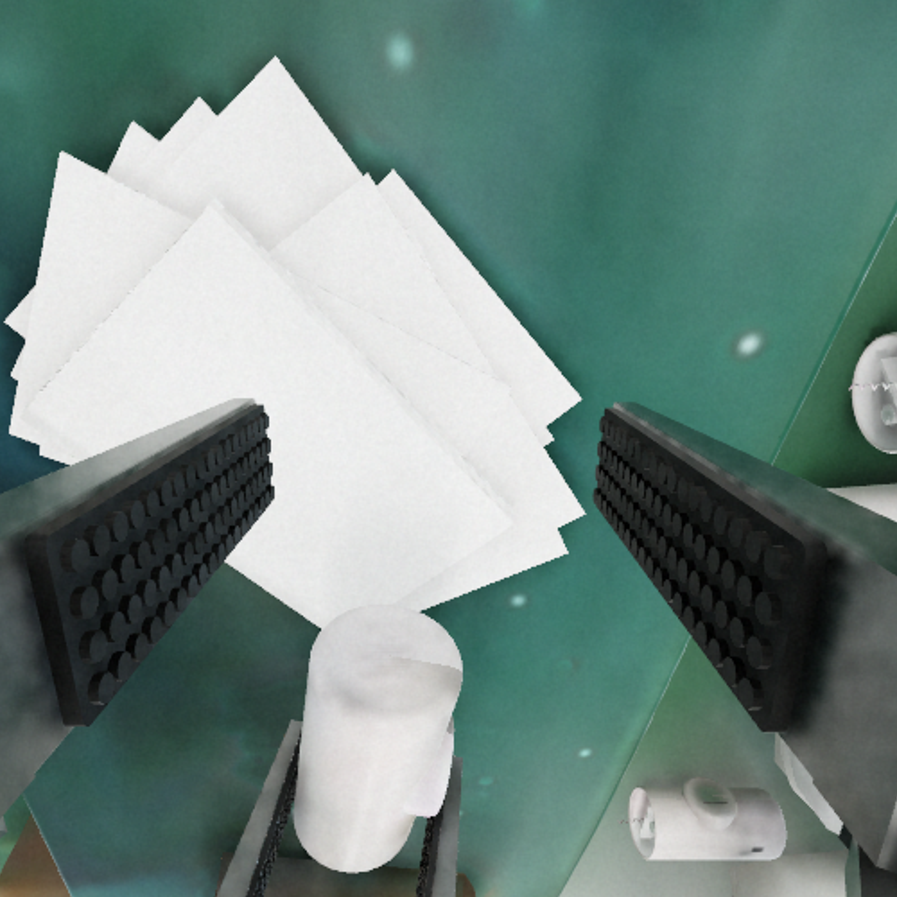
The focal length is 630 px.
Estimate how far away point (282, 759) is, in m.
0.215
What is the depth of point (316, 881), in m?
0.449
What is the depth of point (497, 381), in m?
0.223
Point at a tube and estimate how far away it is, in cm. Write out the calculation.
Position in the image: (366, 792)
Edges: (301, 730), (453, 747)
Size in pixels = √((453 - 301)² + (747 - 730)²) = 153 px
Real size ≈ 4.8 cm
Depth = focal length × real size / size in pixels = 630 × 4.8 / 153 = 19.8 cm
